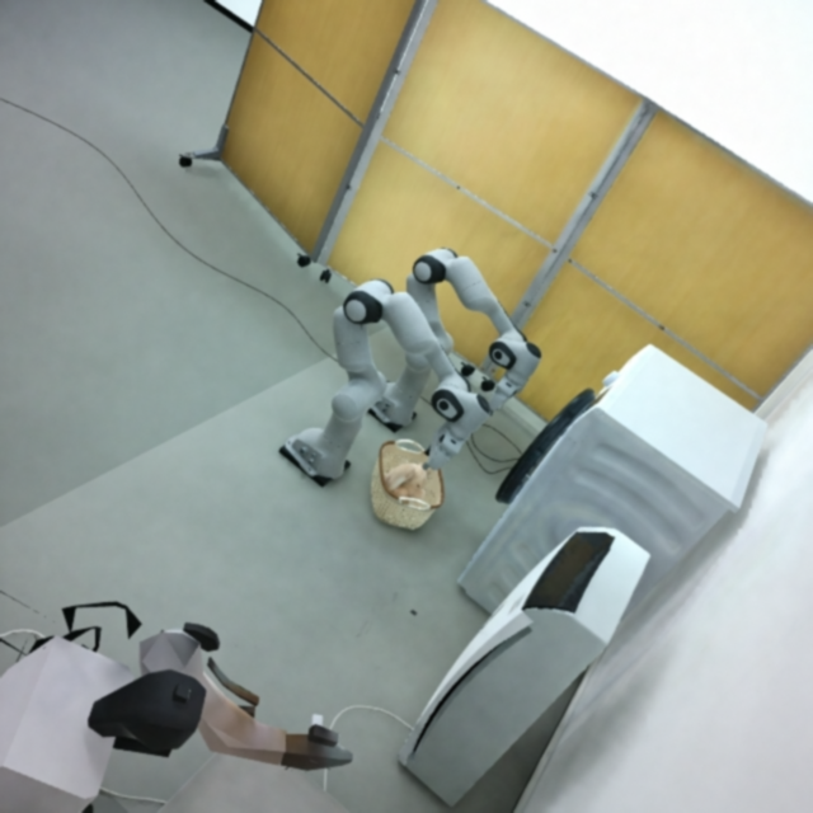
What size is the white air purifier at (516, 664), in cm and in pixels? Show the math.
True size: about 81.4 cm
Opposite edges: (415, 775), (631, 540)
Size in pixels = sqrt((631 - 415)^2 + (775 - 540)^2) = 319 px
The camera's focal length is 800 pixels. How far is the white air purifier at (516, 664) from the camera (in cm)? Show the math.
Depth = focal length * true size / size in pixels = 800 * 81.4 / 319 = 204.1 cm
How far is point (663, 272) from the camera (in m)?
3.048
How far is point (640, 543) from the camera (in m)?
2.256
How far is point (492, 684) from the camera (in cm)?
182.7
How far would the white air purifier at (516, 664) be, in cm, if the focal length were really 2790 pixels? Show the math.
Depth = focal length * true size / size in pixels = 2790 * 81.4 / 319 = 711.9 cm
